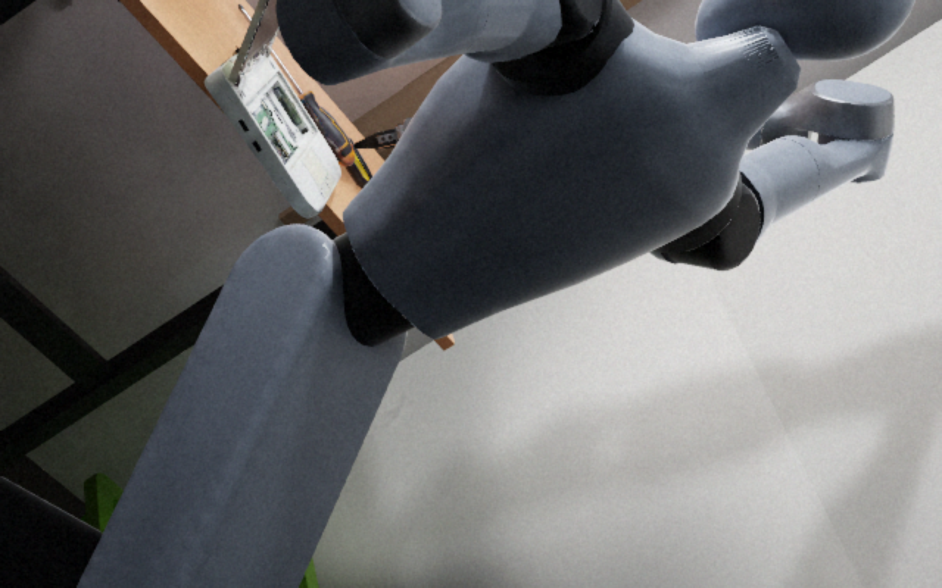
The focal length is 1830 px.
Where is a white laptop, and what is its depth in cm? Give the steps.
Position in the image: (306, 178)
Edge pixels: (237, 47), (312, 217)
Span in pixels = sqrt((312 - 237)^2 + (217 - 47)^2) = 186 px
True span: about 21.2 cm
Distance from the camera = focal length * true span / span in pixels = 1830 * 21.2 / 186 = 208.6 cm
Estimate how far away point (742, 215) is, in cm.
200.8
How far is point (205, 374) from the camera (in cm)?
188.8
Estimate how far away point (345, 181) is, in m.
2.408
